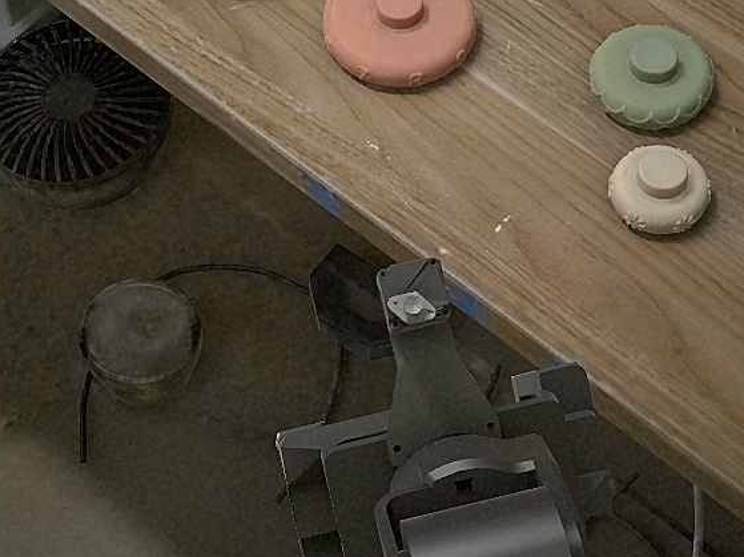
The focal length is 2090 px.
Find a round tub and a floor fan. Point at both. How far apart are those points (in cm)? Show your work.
Round tub: at (140, 352), depth ~ 199.9 cm
Floor fan: at (32, 95), depth ~ 216.3 cm
Offset across the image ~ 28.7 cm
Depth offset = 216.3 - 199.9 = 16.4 cm
Distance = sqrt(offset across the image**2 + depth offset**2) = sqrt(28.7**2 + 16.4**2) = 33.1 cm
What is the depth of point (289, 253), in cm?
214.1
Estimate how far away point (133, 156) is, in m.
2.120
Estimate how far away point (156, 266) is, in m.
2.137
